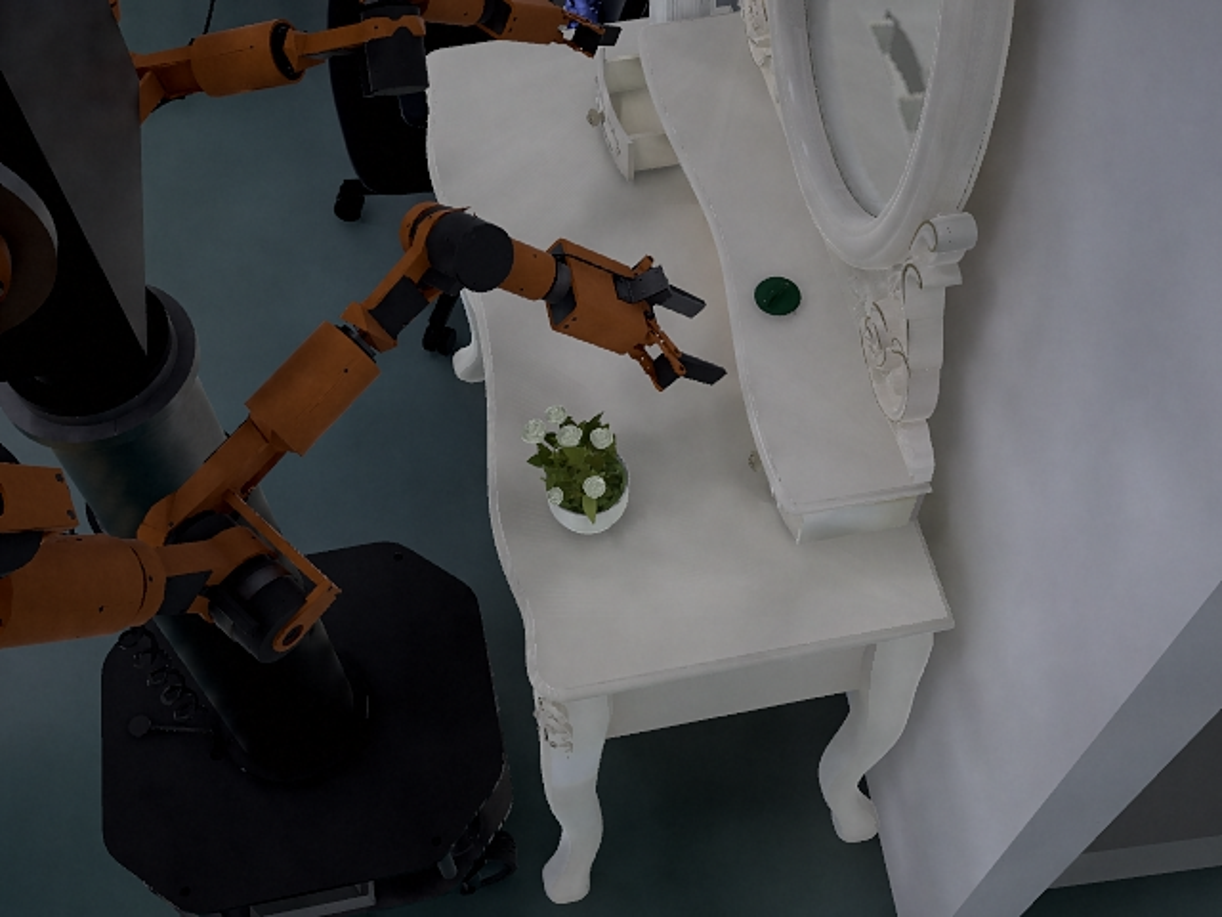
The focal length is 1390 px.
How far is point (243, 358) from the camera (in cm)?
261.6
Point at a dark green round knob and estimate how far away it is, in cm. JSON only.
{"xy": [778, 297], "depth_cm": 158.5}
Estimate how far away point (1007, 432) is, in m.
1.343
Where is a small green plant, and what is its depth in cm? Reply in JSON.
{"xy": [589, 470], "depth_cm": 146.1}
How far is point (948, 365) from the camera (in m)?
1.507
